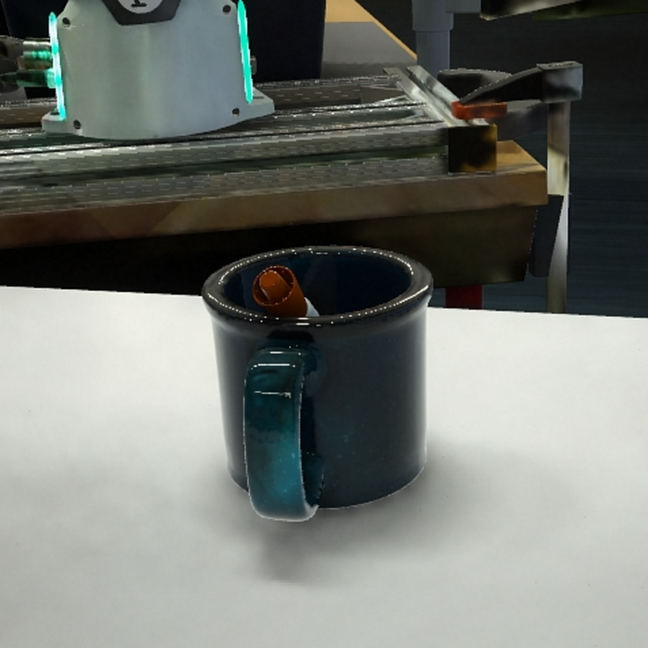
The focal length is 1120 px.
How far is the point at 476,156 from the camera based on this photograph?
86.7 cm

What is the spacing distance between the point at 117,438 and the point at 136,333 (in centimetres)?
14.3

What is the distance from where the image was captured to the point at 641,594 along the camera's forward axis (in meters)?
0.43

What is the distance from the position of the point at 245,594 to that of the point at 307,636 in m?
0.04

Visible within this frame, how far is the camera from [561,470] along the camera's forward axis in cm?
52.1

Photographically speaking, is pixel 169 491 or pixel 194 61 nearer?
pixel 169 491

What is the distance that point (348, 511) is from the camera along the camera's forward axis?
49.7 cm

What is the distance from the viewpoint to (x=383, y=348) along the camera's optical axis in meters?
0.47

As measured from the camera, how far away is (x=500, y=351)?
0.65m

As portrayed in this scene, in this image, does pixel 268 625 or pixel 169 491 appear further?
pixel 169 491

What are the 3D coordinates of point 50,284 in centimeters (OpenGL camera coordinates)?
(-21.4, 3.1, -87.8)

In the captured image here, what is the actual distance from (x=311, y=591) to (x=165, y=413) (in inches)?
7.21

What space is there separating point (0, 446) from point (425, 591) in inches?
9.74

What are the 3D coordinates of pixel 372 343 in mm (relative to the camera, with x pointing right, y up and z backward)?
(21, -8, -471)

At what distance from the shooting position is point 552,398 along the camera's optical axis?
0.59m

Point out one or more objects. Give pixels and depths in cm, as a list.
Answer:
- dark teal cup (281, 385): 44.5 cm

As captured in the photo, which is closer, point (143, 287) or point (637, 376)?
point (637, 376)

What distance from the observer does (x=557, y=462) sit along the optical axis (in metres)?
0.53
